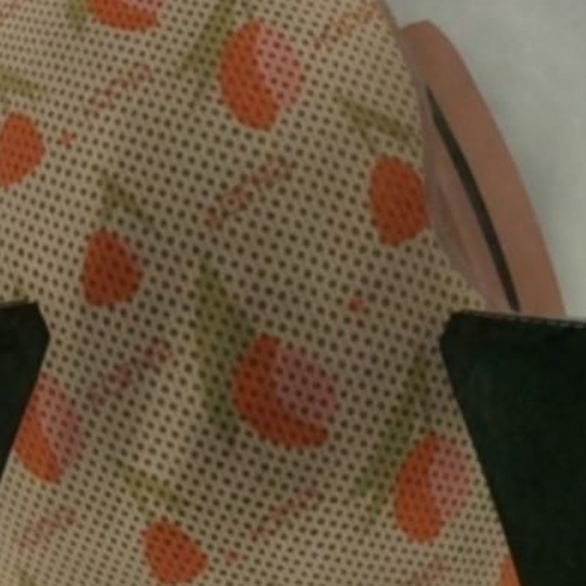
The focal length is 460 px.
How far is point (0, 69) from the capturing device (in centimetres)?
10.9

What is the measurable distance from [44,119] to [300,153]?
7.3 centimetres

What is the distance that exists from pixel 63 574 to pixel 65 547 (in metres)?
0.011

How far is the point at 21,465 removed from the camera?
10.8cm

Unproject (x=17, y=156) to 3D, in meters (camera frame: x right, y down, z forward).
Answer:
(-0.077, -0.037, 0.109)

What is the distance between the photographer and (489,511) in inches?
4.64

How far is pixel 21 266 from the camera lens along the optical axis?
108 mm

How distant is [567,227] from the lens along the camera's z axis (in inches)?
6.42

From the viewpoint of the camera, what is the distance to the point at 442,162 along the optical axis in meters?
0.132

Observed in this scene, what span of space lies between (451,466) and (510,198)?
0.287ft

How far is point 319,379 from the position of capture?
113mm

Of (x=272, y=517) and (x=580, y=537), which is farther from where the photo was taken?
(x=272, y=517)

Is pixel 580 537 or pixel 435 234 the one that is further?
pixel 435 234

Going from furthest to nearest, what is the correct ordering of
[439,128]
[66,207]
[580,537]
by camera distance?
[439,128]
[66,207]
[580,537]

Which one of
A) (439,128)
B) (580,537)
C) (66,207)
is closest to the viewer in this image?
(580,537)

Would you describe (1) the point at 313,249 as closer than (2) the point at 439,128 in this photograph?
Yes

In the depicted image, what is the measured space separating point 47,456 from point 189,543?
4.5 cm

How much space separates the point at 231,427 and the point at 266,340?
0.024m

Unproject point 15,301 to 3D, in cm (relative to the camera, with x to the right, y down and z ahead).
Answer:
(-5.5, 0.3, 8.0)

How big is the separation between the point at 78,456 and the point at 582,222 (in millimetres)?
197

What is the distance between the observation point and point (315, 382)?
11.3 cm

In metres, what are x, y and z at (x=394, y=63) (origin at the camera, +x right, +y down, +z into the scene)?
(0.030, -0.063, 0.116)

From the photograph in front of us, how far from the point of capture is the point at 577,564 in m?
0.050
